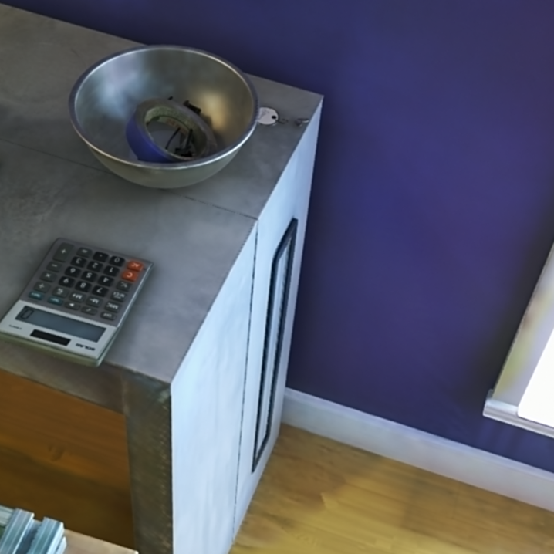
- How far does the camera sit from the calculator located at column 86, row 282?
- 954 millimeters
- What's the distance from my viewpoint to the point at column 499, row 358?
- 1480 millimeters
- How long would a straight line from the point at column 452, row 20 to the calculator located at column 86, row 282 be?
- 489 millimeters
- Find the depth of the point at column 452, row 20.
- 1090 millimeters
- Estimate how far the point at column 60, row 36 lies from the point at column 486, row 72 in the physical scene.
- 516 millimeters
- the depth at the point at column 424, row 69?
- 1149 millimeters
